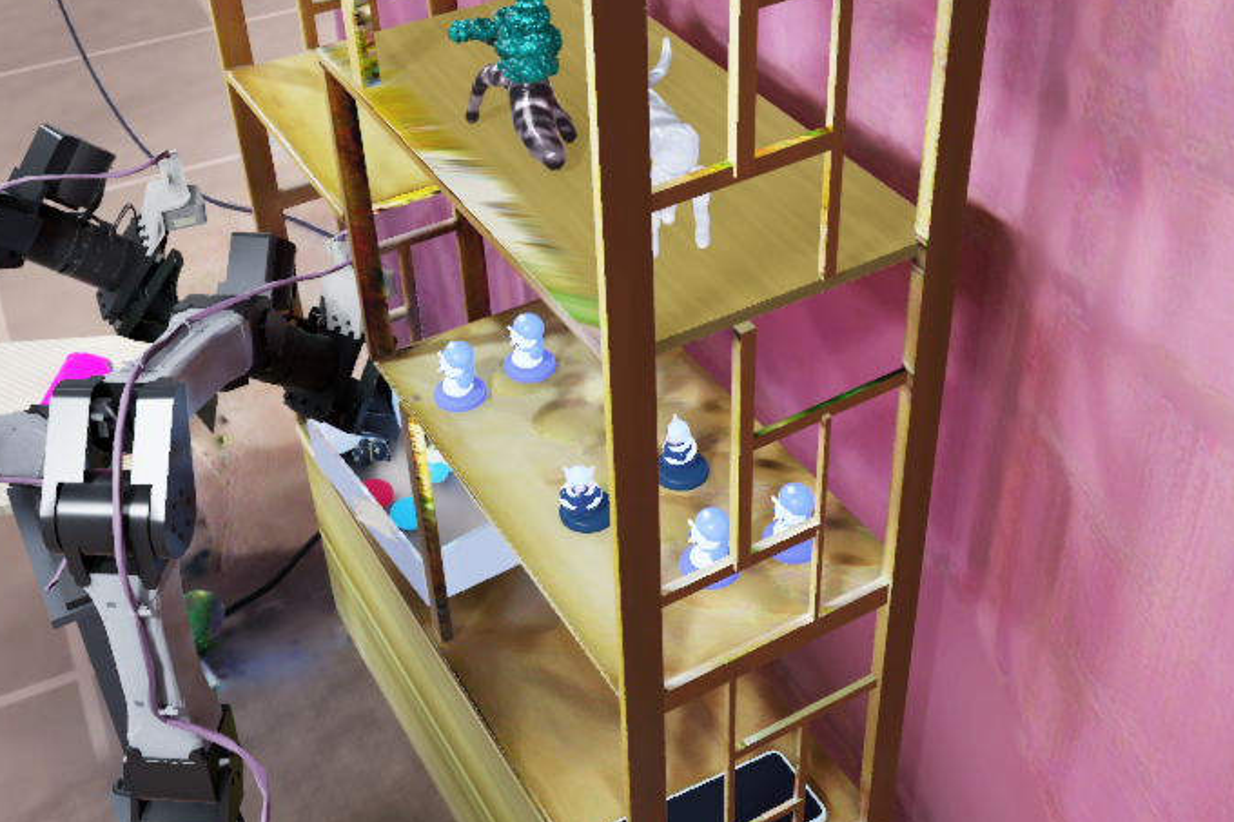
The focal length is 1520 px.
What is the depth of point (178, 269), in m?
1.47
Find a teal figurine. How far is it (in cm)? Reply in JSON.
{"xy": [519, 55], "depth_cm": 98.0}
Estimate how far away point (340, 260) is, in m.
1.45
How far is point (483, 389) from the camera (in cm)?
130.4
